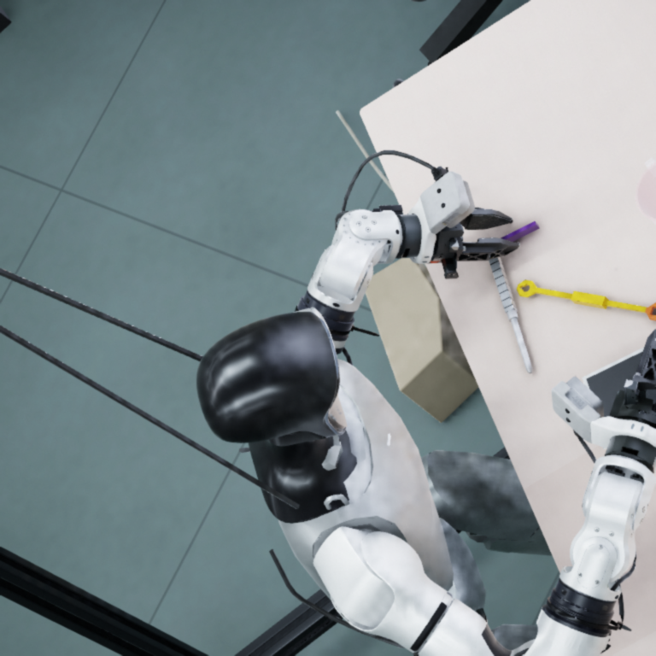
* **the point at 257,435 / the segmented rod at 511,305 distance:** 1.8 feet
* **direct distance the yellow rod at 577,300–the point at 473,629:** 1.6 feet
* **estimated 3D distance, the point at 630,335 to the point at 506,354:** 0.5 feet
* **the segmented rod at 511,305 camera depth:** 8.9 feet
